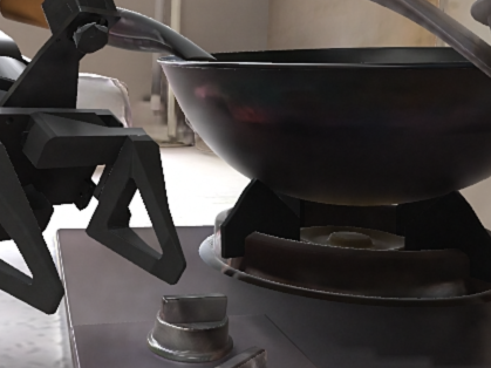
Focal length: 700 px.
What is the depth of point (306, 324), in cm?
40.5
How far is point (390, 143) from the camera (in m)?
0.42
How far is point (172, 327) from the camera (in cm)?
34.4
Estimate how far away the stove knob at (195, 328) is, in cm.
35.9
